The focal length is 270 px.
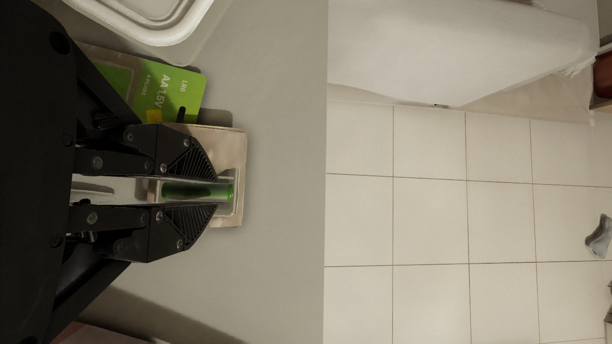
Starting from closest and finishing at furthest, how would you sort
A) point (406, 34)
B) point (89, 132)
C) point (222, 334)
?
point (89, 132) < point (222, 334) < point (406, 34)

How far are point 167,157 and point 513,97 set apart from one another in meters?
1.97

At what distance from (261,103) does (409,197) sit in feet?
4.31

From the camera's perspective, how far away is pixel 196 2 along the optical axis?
6.46 inches

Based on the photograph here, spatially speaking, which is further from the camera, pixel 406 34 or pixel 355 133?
pixel 355 133

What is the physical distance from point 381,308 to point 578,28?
4.377 feet

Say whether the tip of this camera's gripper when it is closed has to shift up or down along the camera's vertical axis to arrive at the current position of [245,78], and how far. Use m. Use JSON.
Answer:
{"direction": "up", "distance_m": 0.093}

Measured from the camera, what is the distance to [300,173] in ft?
0.75

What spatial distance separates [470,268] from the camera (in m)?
1.43

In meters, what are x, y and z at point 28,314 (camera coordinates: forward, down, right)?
(0.058, 0.031, -0.060)

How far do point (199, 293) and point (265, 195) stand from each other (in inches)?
3.52

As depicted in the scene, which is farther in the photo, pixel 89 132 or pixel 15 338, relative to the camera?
pixel 89 132

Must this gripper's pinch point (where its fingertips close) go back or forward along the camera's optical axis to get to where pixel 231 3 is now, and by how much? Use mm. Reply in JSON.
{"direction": "forward", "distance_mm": 37}

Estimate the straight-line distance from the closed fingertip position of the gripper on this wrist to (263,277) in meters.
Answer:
0.08

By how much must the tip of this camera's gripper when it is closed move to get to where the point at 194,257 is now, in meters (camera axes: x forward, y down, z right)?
(0.015, 0.051, -0.010)

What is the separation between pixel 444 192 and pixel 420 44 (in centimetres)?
81.7

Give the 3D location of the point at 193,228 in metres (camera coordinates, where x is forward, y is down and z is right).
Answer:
(0.158, 0.033, -0.066)

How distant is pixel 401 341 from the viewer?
1.32m

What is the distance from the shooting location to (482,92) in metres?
1.24

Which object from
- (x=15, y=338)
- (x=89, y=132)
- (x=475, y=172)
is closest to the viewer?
(x=15, y=338)

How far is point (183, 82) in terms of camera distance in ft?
0.68

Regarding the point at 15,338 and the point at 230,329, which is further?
the point at 230,329

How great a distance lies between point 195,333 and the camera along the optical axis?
0.20 metres

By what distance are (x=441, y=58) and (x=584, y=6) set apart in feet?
2.14

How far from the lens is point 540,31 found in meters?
0.87

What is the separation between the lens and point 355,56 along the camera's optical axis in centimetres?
103.6

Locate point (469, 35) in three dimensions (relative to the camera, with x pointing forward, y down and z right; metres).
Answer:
(0.889, -0.453, 0.542)
